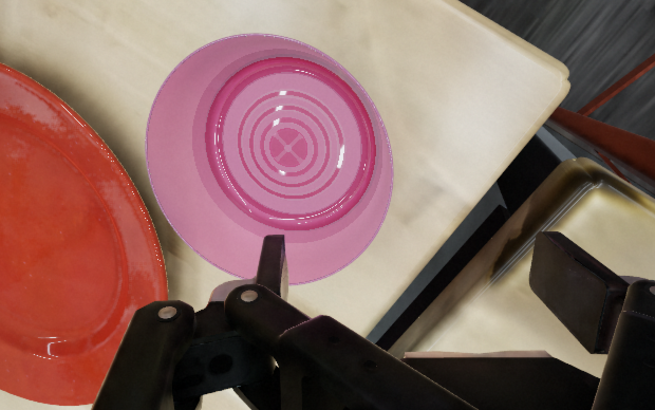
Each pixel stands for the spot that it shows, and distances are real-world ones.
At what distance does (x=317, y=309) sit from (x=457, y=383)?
0.659 ft

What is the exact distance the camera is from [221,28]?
0.759 ft

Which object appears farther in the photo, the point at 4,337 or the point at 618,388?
the point at 4,337

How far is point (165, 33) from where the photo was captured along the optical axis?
23.9 centimetres

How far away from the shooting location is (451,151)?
0.756ft

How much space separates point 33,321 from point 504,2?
1.075m

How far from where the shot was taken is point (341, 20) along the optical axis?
21.8 centimetres

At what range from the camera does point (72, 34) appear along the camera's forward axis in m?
0.250

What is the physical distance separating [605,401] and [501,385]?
0.056ft

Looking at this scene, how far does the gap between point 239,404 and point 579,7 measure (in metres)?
1.069

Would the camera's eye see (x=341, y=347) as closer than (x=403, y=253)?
Yes

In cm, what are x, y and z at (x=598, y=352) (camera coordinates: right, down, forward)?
(7.3, 4.0, 12.8)

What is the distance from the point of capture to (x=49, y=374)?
0.333m

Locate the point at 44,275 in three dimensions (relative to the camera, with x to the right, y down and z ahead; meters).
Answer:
(-0.205, 0.051, 0.316)

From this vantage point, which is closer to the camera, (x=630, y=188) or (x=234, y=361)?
(x=234, y=361)

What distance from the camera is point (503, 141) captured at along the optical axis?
22.4 centimetres

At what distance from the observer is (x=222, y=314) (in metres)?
0.111
